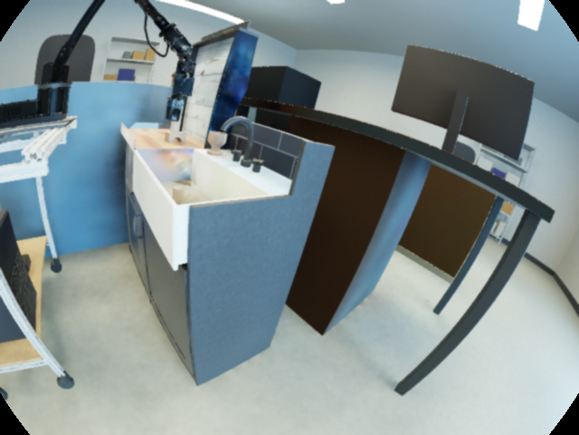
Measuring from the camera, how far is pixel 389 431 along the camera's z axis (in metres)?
0.44

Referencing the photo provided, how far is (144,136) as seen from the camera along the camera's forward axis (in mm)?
621

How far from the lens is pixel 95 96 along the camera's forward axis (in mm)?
598

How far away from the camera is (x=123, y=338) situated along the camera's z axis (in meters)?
0.53

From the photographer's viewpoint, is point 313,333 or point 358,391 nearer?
point 358,391

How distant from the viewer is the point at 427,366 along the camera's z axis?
506 millimetres

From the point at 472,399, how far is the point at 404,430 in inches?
15.35

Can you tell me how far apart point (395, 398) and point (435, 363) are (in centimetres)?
20.3

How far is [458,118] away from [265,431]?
1212 mm

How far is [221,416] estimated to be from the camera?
1.411ft

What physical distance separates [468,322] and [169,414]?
31.29 inches

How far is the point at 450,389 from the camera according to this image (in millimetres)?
577

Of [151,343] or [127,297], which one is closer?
[151,343]

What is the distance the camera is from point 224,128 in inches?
17.24

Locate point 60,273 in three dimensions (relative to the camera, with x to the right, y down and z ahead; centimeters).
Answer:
(-93.7, 22.7, 60.3)

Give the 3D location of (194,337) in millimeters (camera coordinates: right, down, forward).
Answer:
(-187, 237, 393)

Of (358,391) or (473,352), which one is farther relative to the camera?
(473,352)
